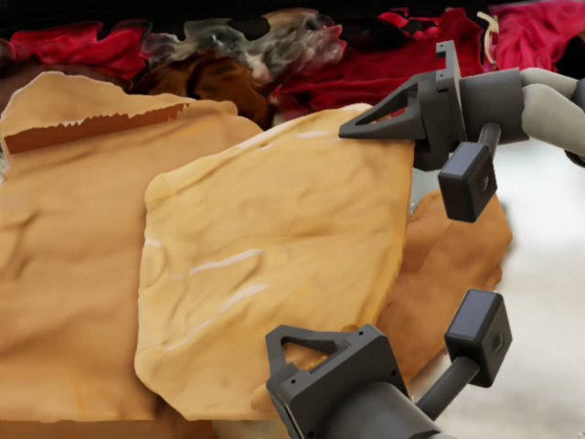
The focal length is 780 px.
[request] Compare the depth of the point at (63, 129) and the crumpled red cloth located at (80, 35); which is closer to the camera?
[reply] point at (63, 129)
[request] What depth would a depth sensor at the camera report for the point at (432, 78), in millimeters? Leave out the unit.
[reply] 620
[request] Please verify whether the lens is less than 1000 millimetres from the point at (41, 302).
[reply] Yes
[request] How much more remote from the camera is the point at (7, 80) than the point at (398, 98), in millimeters? Leave out the unit.
[reply] 260
